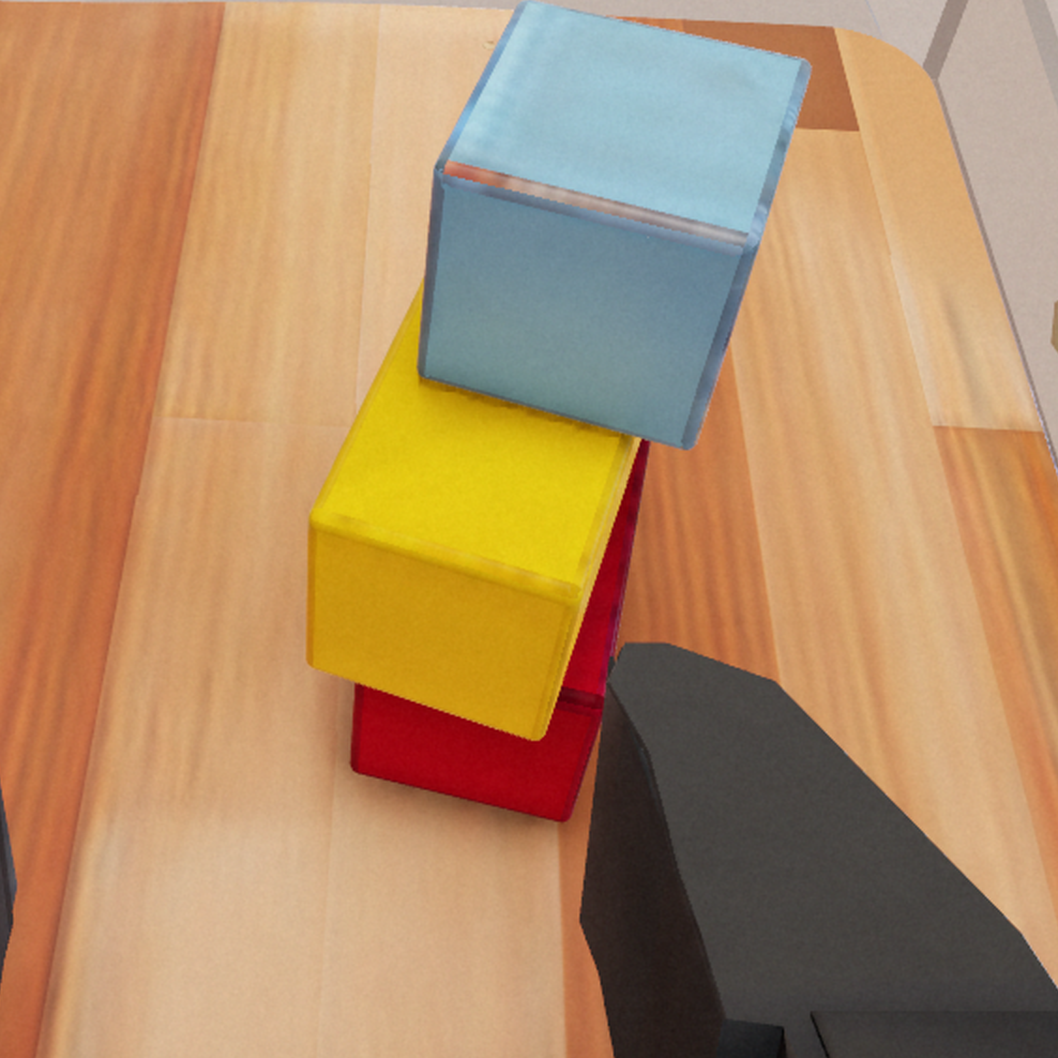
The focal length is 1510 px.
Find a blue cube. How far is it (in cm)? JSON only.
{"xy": [646, 222], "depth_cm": 13.4}
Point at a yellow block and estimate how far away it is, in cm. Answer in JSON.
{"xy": [424, 574], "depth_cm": 14.9}
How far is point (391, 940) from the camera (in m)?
0.183
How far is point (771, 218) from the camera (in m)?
0.266
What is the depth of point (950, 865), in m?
0.084
